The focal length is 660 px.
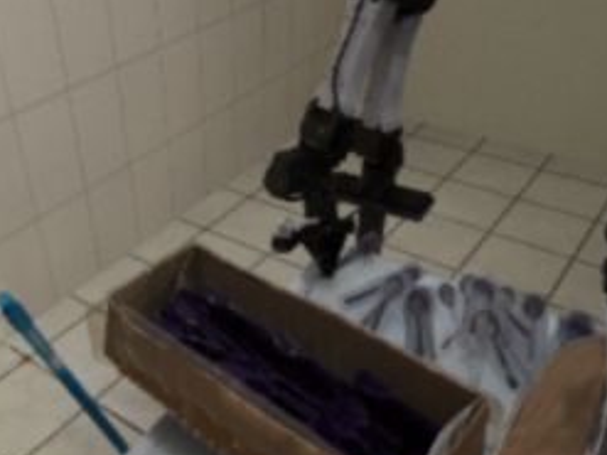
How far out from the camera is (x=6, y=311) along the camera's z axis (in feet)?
2.501

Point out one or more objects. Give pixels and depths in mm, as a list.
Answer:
- blue pole [40,348]: 832 mm

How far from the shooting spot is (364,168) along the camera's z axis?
1.289 m

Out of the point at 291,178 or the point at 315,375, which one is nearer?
the point at 315,375

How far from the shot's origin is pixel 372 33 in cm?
108.4

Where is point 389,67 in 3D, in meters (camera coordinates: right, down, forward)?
(0.137, -0.262, 1.164)

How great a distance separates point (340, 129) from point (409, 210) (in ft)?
0.829

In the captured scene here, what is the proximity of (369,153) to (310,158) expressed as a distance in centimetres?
16.9

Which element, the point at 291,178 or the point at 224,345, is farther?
the point at 291,178

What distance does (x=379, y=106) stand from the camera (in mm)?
1200

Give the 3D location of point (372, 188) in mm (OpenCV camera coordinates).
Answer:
(125, -72, 1297)

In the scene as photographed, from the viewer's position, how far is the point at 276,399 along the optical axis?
0.920 m

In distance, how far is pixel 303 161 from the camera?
3.609 ft

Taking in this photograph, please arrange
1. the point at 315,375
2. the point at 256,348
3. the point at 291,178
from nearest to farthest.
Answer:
the point at 315,375 → the point at 256,348 → the point at 291,178

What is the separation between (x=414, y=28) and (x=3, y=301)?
77.8 centimetres

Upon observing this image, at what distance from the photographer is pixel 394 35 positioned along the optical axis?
113.9cm

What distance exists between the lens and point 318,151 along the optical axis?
1.141 meters

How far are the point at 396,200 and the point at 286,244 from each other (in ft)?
0.934
